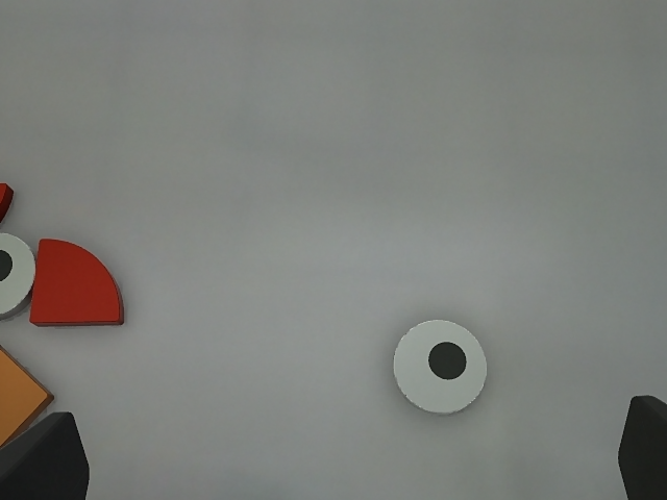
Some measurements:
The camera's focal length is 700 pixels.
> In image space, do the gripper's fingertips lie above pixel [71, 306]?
No.
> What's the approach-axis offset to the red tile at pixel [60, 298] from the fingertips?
79mm forward.
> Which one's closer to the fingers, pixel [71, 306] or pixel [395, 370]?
The answer is pixel [395, 370].
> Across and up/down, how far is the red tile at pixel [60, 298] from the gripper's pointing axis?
Go 77mm to the left and 30mm down.
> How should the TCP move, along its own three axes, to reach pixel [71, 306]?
Go 74mm to the left, 31mm down and 77mm forward.
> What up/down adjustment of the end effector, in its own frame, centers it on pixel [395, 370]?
The gripper's vertical error to pixel [395, 370], expressed in its own frame, is 42mm down.
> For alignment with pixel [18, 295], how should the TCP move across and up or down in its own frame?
The sideways and vertical offset from the gripper's axis to pixel [18, 295] is 89mm to the left and 29mm down.
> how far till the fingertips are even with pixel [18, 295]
80mm from the fingertips.
